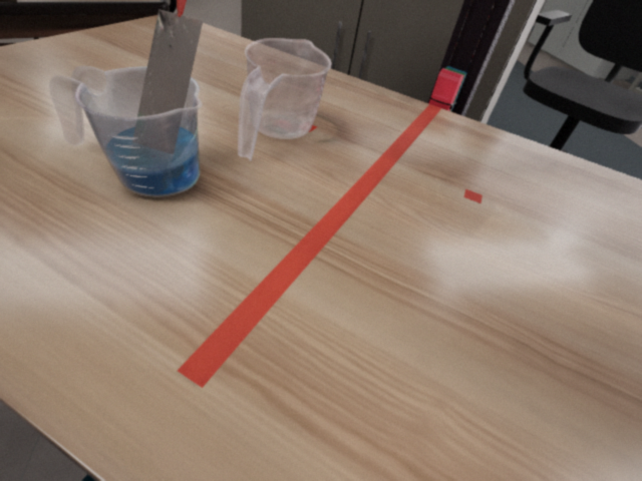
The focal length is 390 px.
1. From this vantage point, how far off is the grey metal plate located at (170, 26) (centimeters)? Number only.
33.2
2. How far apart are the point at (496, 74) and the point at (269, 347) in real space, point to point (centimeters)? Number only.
109.5
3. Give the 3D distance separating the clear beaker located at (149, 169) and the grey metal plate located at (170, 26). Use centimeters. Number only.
12.6
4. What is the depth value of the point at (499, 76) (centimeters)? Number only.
106.7
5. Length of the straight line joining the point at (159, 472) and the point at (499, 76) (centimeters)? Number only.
118.7
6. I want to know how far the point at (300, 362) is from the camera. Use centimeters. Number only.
25.8
